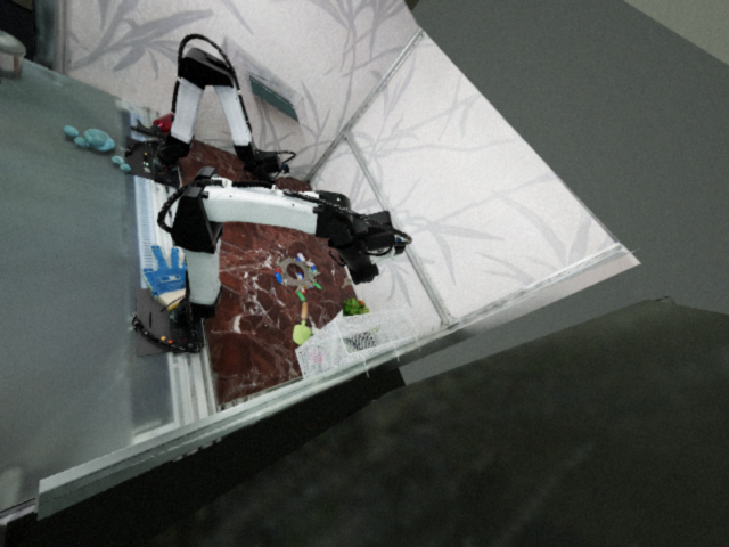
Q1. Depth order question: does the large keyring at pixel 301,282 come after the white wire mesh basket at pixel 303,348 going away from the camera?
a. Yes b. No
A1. a.

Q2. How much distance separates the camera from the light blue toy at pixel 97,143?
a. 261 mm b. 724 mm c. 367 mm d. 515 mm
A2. b.

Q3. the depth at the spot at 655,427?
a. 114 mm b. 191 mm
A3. b.

